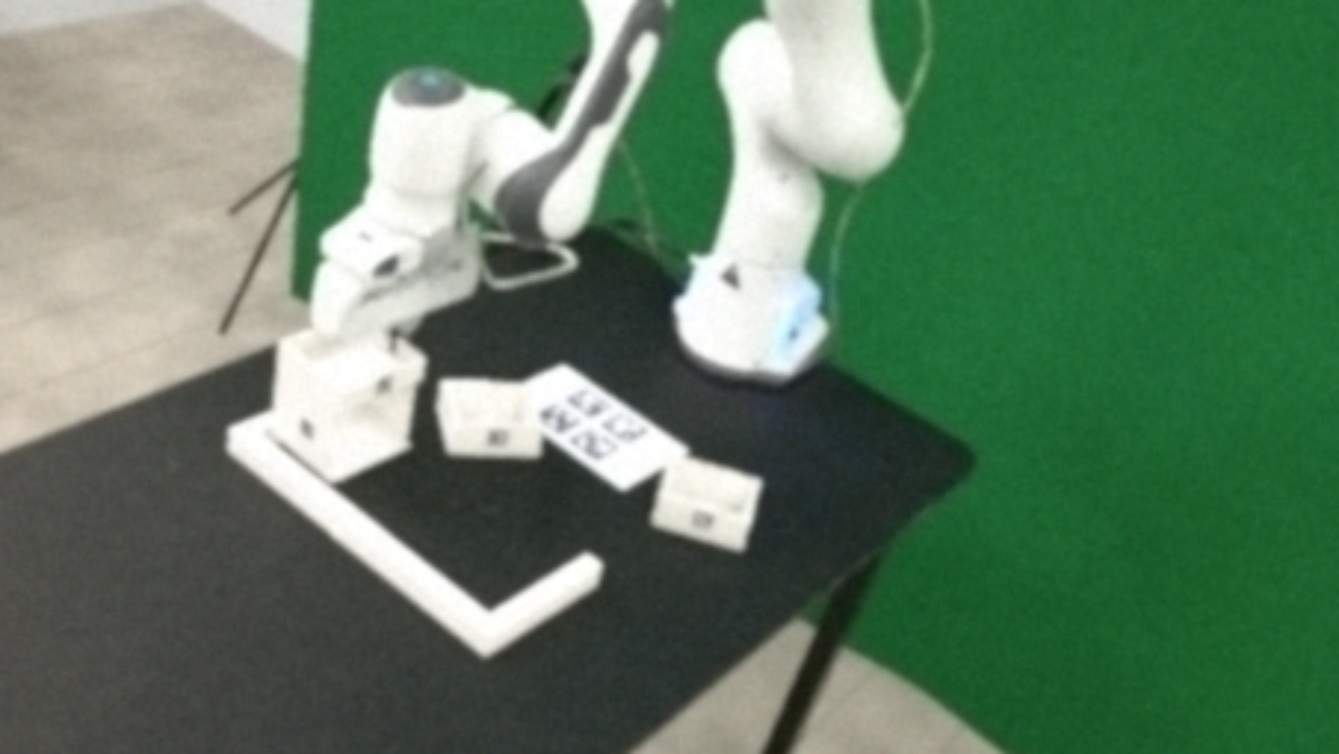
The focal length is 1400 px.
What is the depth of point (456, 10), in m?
2.53
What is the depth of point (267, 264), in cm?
316.4
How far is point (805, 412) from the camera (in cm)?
182.9
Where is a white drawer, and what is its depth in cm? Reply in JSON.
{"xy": [702, 507], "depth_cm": 155.6}
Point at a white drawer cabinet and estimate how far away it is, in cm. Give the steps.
Position in the image: (368, 415)
Edge pixels: (275, 400), (410, 411)
Size in the image = √((410 - 275)² + (411 - 400)²) = 135 px
Physical size ≈ 14.4 cm
Distance = focal length · physical size / size in the image = 1400 · 14.4 / 135 = 149.3 cm
